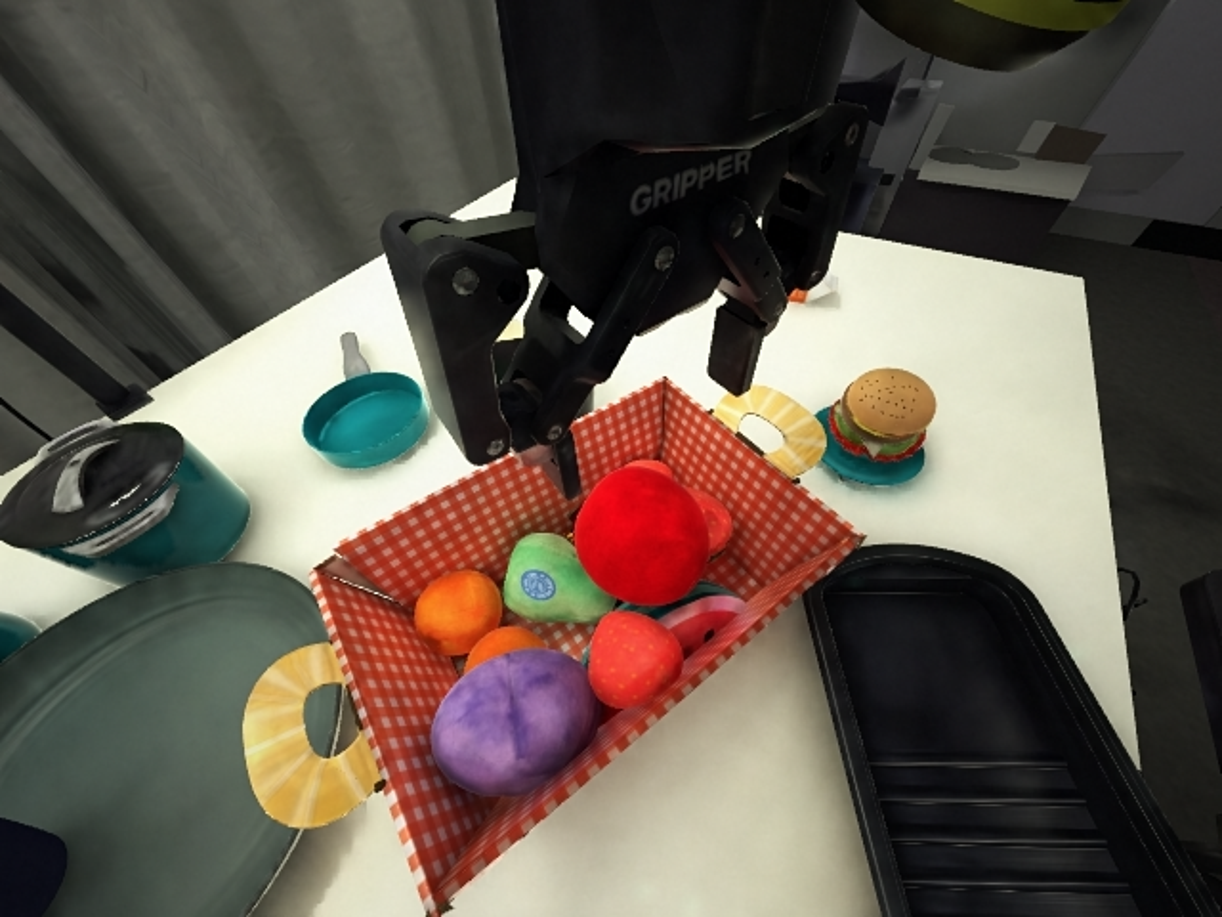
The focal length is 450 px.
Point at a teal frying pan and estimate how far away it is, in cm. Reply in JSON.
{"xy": [377, 411], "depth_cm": 47.1}
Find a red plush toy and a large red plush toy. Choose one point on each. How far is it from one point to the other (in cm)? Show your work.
Red plush toy: at (634, 667), depth ≈ 22.1 cm
Large red plush toy: at (665, 539), depth ≈ 23.8 cm
Offset in the image plane ≈ 6.3 cm
Depth offset = 23.8 − 22.1 = 1.7 cm
Total distance = √(offset in the image plane² + depth offset²) = √(6.3² + 1.7²) = 6.5 cm
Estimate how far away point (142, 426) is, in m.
0.353
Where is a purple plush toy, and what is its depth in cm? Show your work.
Position in the image: (520, 696)
Edges: (466, 672), (563, 768)
Span in the image = √((563 − 466)² + (768 − 672)²) = 136 px
True span ≈ 6.6 cm
Distance = focal length × true span ÷ span in the image = 450 × 6.6 ÷ 136 = 21.8 cm
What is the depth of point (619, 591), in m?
0.252
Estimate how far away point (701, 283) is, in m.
0.137
